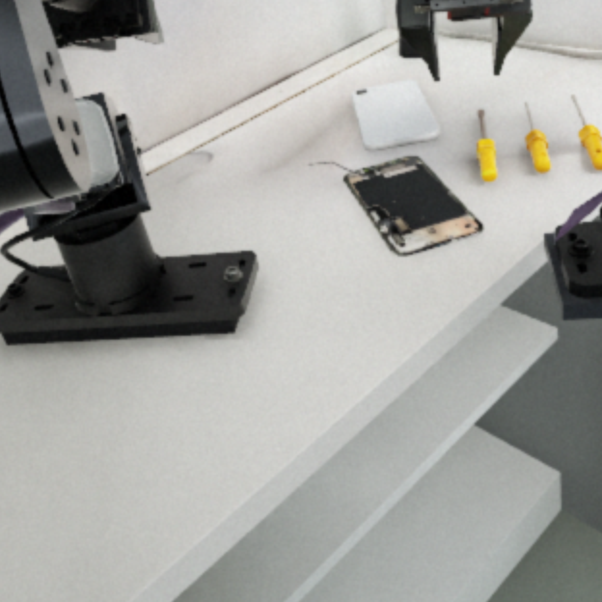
**Question:** Work out how far the black phone display at pixel (x=373, y=186) is from the camera's viewpoint. Report lengths in cm.
**Answer:** 63.9

**Question:** Work out how far the spot at pixel (x=583, y=344) is from the camera's viewpoint. Report lengths in cm.
**Answer:** 103.3

**Question:** Work out how far the spot at pixel (x=450, y=510) is from the camera's viewpoint. Report lengths in cm.
**Answer:** 121.1

**Question:** Work out how far the spot at pixel (x=431, y=124) is from the camera's viewpoint. Report lengths in cm.
**Answer:** 70.4

**Question:** Work out how far the spot at pixel (x=24, y=296) is from the camera's viewpoint. Report lengths in cm.
**Answer:** 55.9

